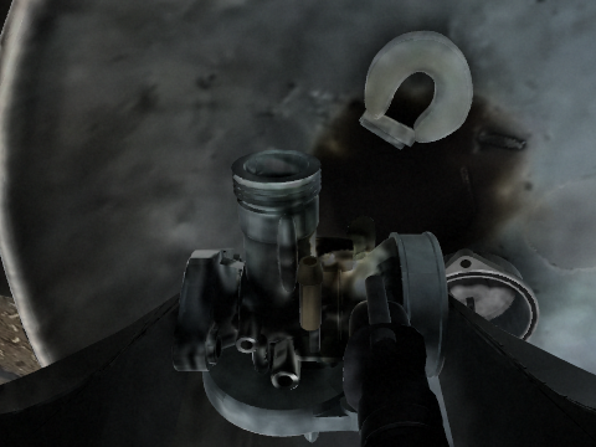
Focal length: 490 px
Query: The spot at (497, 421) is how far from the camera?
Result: Approx. 9.8 centimetres.
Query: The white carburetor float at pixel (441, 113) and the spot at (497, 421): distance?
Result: Approx. 11.2 centimetres.
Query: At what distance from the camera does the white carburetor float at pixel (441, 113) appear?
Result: Approx. 17.5 centimetres.
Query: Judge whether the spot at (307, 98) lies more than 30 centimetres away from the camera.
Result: No.
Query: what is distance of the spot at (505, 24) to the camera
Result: Approx. 16.0 centimetres.
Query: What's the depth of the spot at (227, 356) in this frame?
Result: Approx. 15.5 centimetres.
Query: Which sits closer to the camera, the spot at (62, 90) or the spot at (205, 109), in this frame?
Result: The spot at (62, 90).
